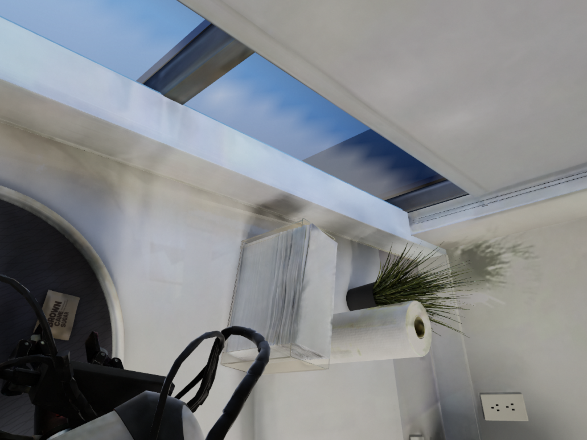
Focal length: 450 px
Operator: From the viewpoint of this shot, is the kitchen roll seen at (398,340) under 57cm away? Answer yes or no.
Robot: no
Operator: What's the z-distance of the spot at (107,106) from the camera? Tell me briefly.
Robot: Approximately 67.4cm.
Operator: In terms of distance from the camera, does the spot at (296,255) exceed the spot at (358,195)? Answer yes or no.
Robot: no
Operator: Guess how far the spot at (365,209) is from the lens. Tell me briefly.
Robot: It's 120.3cm away.
